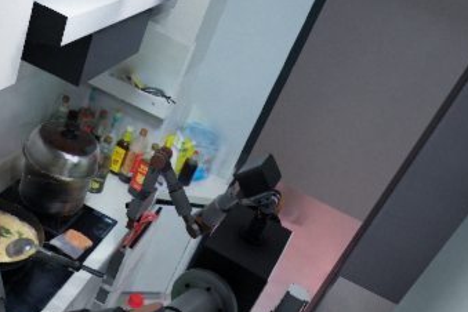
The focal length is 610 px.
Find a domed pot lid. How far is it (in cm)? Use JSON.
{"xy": [57, 137], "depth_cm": 218.2}
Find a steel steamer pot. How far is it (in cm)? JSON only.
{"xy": [66, 198], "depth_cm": 225.4}
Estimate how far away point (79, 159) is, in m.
2.17
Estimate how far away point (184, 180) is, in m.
2.95
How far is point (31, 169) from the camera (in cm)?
221.0
